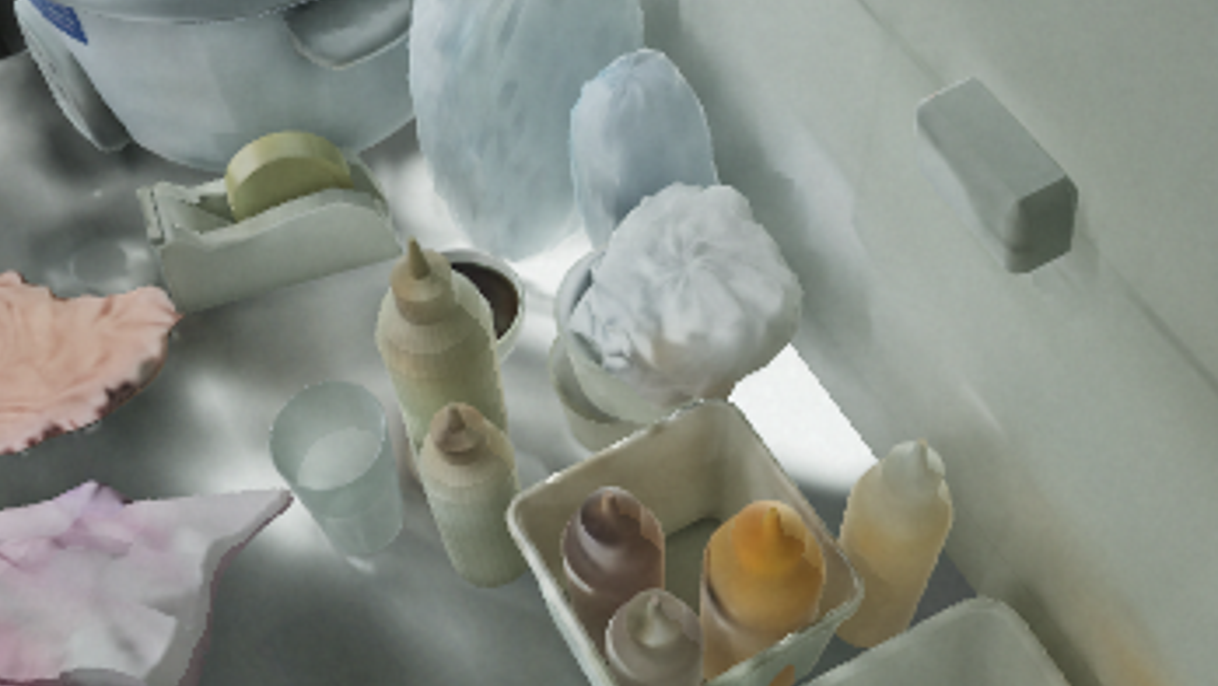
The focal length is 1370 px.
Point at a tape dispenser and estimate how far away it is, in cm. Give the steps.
Location: (243, 225)
Edge pixels: (151, 244), (381, 183)
Apparent span = √((381 - 151)² + (244 - 183)²) = 238 px
True span ≈ 19.0 cm
Distance = focal length × true span / apparent span = 1370 × 19.0 / 238 = 109.4 cm
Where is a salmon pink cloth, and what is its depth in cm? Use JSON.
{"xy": [82, 358], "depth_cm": 106.8}
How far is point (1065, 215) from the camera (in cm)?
67.0
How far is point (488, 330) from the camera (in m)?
0.88
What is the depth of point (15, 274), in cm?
110.8
